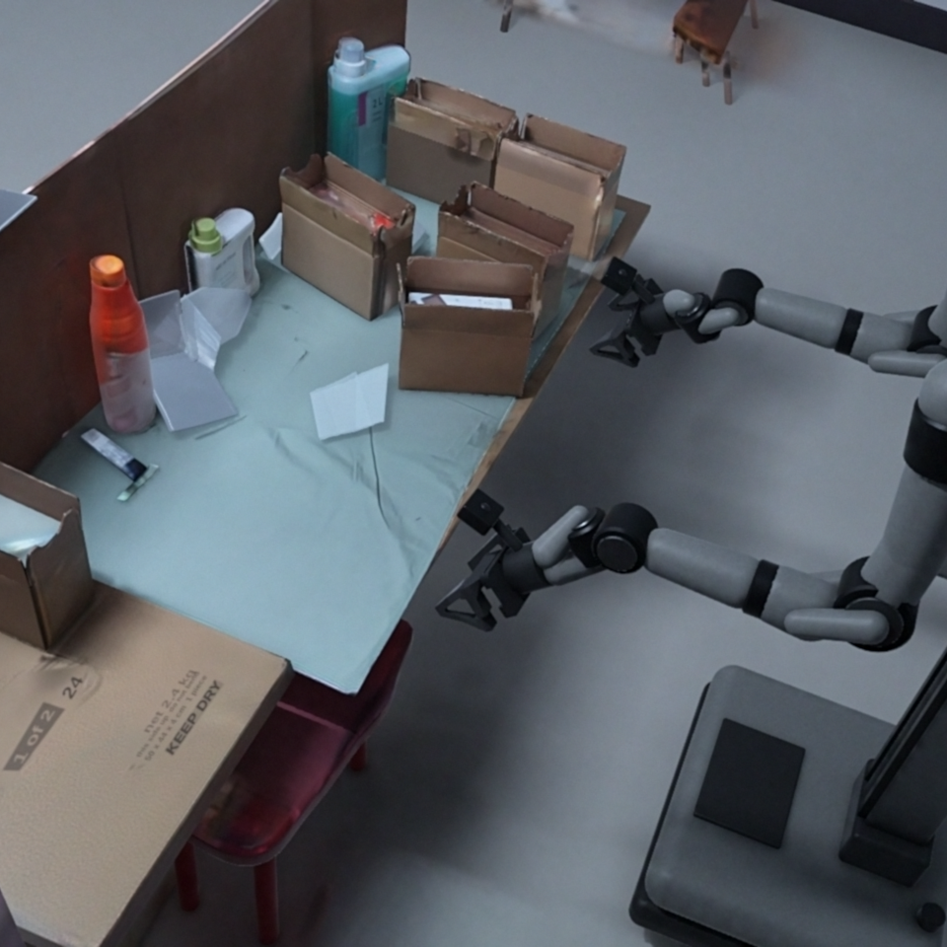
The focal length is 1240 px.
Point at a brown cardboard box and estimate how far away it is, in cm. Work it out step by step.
Position in the image: (482, 360)
Edges: (401, 322), (535, 330)
Span in the image = sqrt((535 - 401)**2 + (330 - 322)**2) = 134 px
Physical span ~ 21.3 cm
Depth = focal length * physical span / span in the image = 1240 * 21.3 / 134 = 197.1 cm
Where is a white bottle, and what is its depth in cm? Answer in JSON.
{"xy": [210, 268], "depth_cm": 202.2}
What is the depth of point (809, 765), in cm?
211.4
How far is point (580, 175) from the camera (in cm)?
227.5
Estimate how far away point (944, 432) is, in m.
1.164
